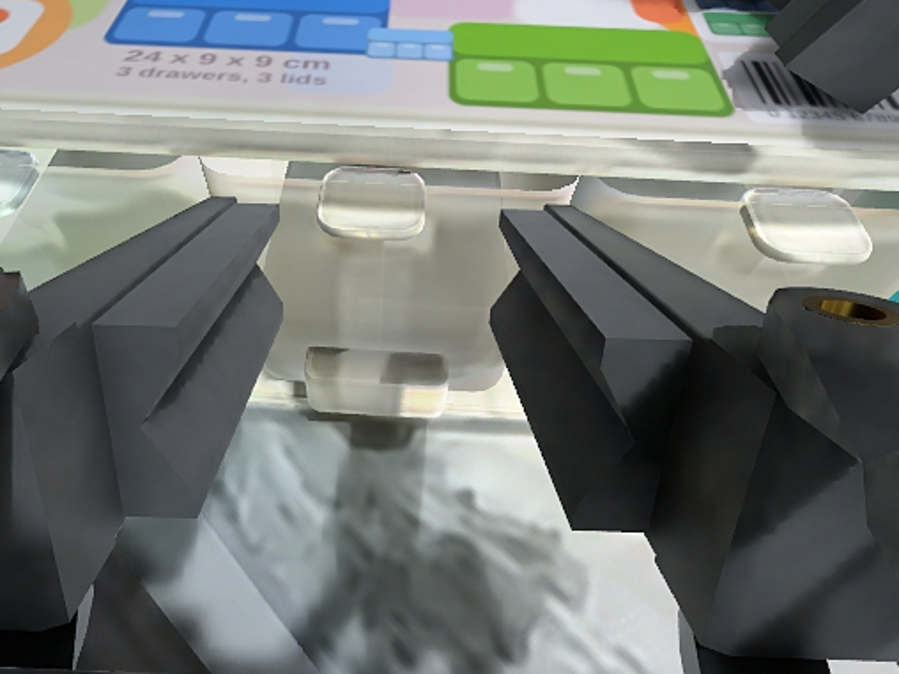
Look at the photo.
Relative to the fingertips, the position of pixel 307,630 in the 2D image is lower.
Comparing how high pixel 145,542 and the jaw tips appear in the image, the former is lower.
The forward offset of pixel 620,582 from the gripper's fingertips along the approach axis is 1.2 cm.
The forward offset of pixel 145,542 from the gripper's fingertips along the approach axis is 1.1 cm.
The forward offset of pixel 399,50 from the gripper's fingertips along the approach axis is 3.5 cm.
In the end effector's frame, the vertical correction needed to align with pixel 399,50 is 3.6 cm up.
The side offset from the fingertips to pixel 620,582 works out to 5.8 cm right.
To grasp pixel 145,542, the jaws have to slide left.
